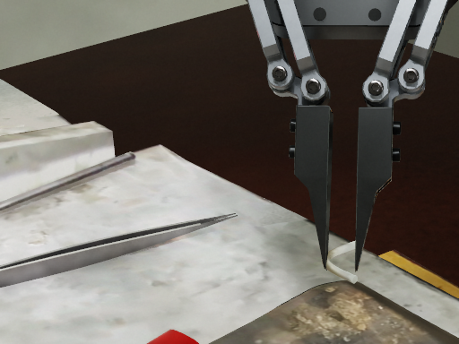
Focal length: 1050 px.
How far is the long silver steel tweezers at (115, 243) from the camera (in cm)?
52.5
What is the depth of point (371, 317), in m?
0.408
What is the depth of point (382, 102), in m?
0.385
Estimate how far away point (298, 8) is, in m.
0.386
